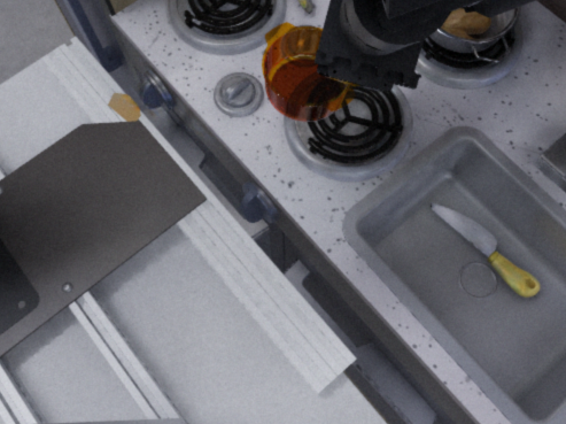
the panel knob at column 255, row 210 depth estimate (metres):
0.59
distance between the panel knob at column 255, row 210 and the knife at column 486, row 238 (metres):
0.25
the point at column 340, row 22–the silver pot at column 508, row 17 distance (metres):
0.27
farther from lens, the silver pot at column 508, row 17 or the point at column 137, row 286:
silver pot at column 508, row 17
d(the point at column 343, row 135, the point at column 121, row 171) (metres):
0.22
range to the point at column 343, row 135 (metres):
0.54
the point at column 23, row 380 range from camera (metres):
0.43
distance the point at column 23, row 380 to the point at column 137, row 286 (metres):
0.12
